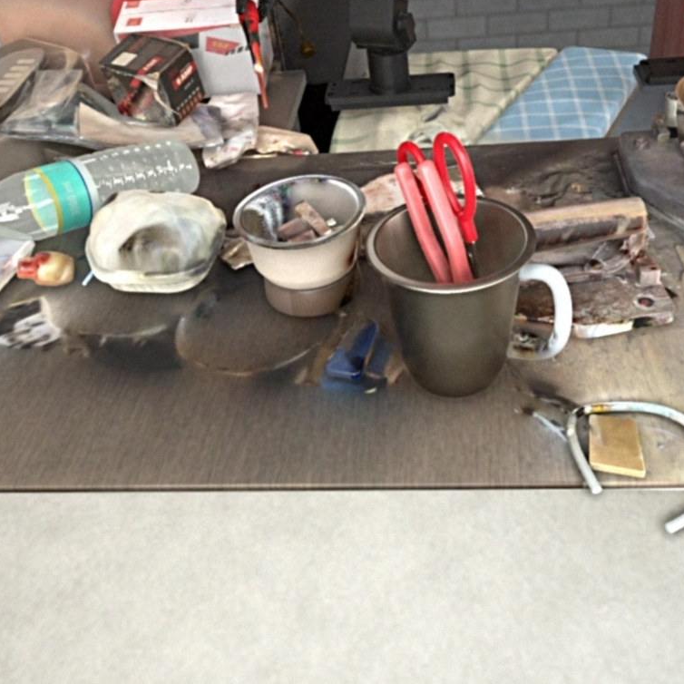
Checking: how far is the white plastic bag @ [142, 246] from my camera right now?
Around 33.2 inches.
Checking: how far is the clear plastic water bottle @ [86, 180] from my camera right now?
Around 37.2 inches.
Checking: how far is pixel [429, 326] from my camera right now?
Around 26.0 inches.
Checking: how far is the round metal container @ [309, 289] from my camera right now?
Around 32.6 inches.
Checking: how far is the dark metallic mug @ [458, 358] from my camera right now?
Around 26.9 inches.
